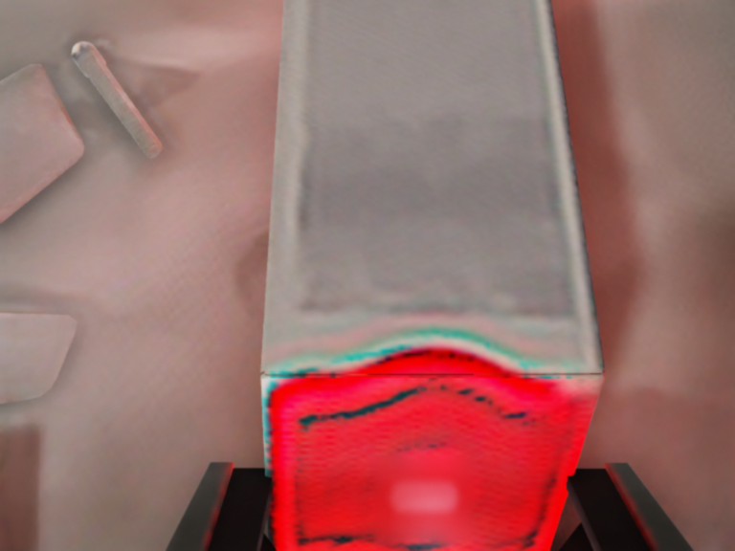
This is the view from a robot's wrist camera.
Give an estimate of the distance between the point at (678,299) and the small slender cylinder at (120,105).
Between the point at (678,299) and the small slender cylinder at (120,105), the distance is 15.5 cm.
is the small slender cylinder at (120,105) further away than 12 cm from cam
yes
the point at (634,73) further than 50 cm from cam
no
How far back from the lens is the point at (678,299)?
The distance between the camera and the point at (678,299) comes out to 21.1 cm.
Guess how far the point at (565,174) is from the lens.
In this image, the depth of the point at (565,174) is roughly 16.3 cm.
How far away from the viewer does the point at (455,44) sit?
The range from the camera to the point at (455,44) is 18.0 cm.
